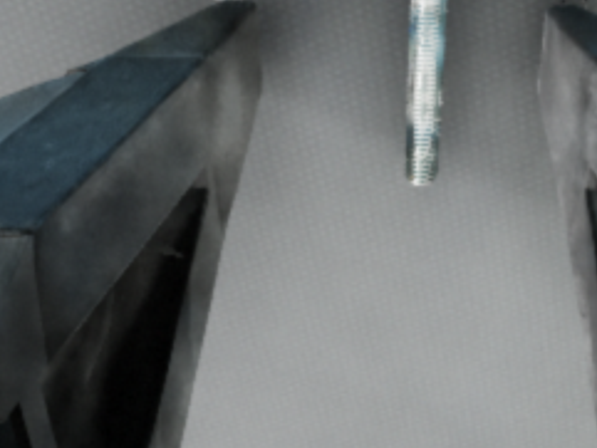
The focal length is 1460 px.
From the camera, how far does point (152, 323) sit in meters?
0.135

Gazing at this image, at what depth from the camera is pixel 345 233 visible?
18.6cm

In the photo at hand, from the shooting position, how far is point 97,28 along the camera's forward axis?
0.168 metres

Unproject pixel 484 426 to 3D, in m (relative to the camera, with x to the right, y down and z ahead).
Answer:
(0.027, 0.029, 0.209)

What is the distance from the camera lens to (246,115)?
0.523 feet

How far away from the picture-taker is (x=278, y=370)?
0.203m

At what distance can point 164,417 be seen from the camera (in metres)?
0.131

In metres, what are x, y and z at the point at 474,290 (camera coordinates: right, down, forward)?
(0.023, 0.009, 0.191)

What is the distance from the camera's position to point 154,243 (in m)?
0.142

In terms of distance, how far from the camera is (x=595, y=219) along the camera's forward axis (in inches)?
5.53

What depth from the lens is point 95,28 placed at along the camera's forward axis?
0.551 feet

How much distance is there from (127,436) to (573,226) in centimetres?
5.1

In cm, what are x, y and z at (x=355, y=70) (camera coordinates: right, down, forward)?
(0.7, -1.8, 17.0)
